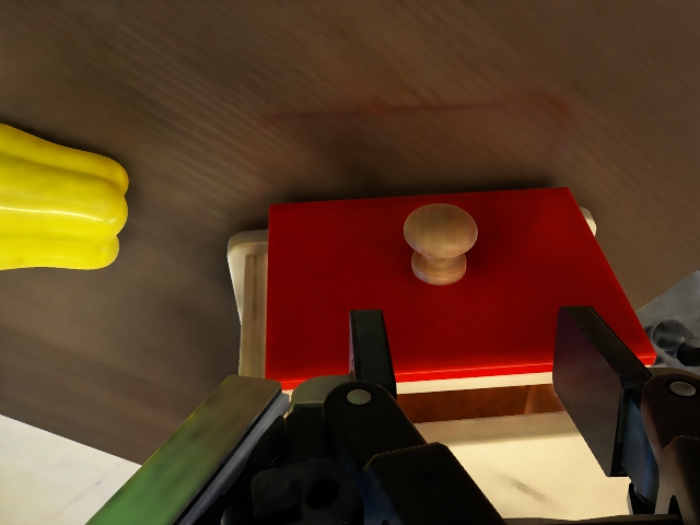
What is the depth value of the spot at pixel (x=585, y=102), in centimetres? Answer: I'd say 26.5 centimetres.
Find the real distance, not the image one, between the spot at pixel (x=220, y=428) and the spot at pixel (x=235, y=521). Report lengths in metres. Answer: Approximately 0.020 metres.
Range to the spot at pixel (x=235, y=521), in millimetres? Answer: 119 millimetres.
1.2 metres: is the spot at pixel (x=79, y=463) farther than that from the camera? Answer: Yep
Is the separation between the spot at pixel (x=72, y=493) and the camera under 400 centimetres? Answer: Yep
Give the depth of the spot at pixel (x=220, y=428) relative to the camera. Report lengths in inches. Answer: Depth: 4.2 inches.
